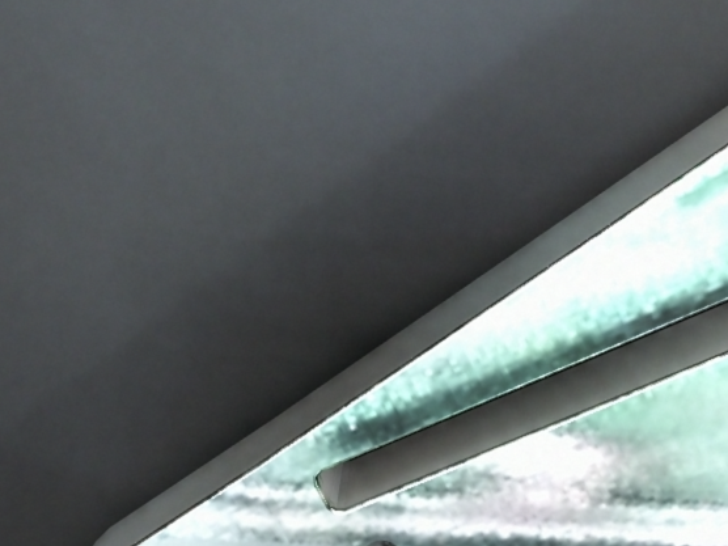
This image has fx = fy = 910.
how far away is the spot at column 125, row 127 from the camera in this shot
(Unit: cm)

About 17.9 cm.

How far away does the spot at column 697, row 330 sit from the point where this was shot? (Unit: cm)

17.6 cm or so.

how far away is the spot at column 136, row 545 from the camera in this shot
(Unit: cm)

Somewhere near 18.1 cm.

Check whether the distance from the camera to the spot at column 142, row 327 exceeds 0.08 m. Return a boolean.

true

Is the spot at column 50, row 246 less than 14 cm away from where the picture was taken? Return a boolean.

false

